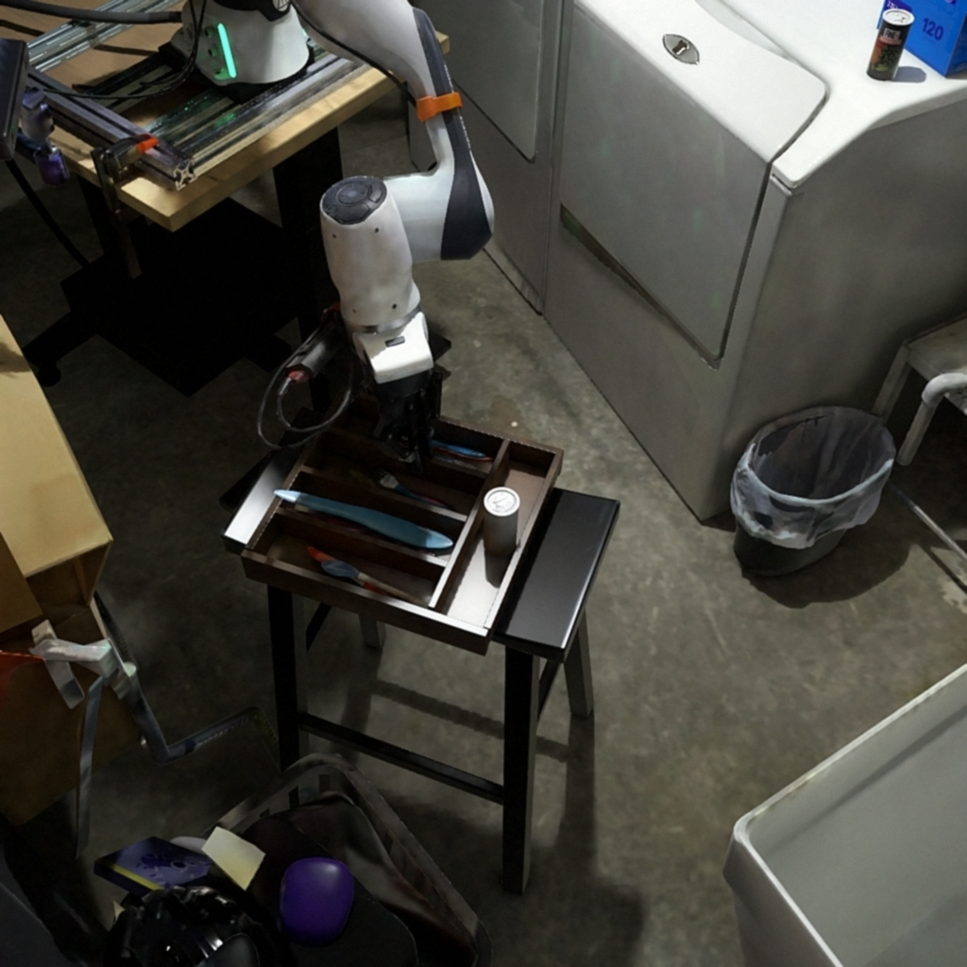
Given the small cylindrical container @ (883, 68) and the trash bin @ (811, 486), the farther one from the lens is the trash bin.
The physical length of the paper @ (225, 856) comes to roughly 0.08 m.
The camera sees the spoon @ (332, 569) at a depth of 1.27 m.
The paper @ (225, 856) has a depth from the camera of 1.35 m.
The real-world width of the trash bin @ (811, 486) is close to 0.27 m.
